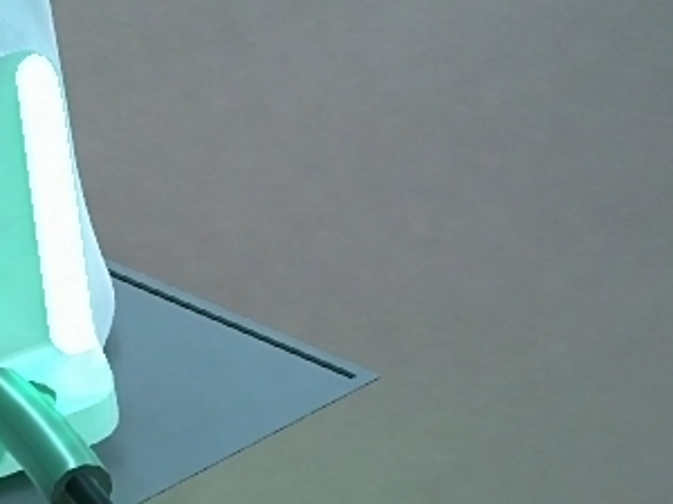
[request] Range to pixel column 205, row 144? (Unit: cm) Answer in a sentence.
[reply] It's about 121.9 cm away.
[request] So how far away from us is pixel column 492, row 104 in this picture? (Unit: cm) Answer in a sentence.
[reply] It's about 124.1 cm away.
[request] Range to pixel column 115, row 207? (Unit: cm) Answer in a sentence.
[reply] I'd estimate 118.6 cm.
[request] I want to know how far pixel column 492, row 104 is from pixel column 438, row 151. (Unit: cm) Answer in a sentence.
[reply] That's roughly 3.2 cm.
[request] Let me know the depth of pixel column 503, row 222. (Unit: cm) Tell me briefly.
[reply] About 117.9 cm.
